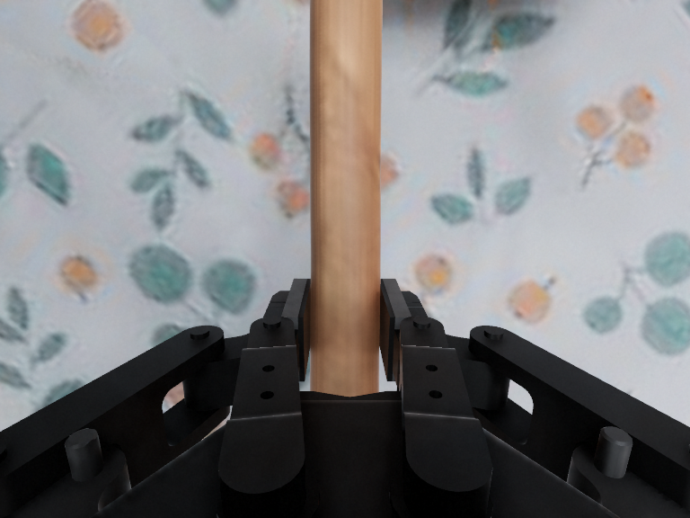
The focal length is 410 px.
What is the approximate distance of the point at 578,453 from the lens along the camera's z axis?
80mm

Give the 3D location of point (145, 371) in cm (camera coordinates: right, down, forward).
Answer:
(-4.5, 2.5, 9.2)

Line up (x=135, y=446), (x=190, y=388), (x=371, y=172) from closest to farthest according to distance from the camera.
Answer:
1. (x=135, y=446)
2. (x=190, y=388)
3. (x=371, y=172)

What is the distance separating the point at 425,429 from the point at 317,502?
1.9 cm

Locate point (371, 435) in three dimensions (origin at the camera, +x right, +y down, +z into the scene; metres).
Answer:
(0.005, 0.032, 0.075)

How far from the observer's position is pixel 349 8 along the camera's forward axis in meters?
0.133

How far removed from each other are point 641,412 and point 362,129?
0.344 ft

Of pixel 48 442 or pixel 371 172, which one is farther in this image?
pixel 371 172

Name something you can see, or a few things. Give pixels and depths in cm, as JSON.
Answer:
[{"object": "brown wooden rolling pin", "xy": [358, 315], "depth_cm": 13.8}]

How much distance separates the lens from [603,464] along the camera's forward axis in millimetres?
75

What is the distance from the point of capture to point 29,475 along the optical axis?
0.221ft

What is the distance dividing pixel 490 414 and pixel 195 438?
7.6cm

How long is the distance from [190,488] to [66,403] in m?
0.036

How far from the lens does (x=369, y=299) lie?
14.0 centimetres

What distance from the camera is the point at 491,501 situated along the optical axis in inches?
2.38

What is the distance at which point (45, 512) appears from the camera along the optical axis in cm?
6.7

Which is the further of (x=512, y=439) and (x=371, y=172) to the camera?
(x=371, y=172)

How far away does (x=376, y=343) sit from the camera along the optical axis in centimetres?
14.5
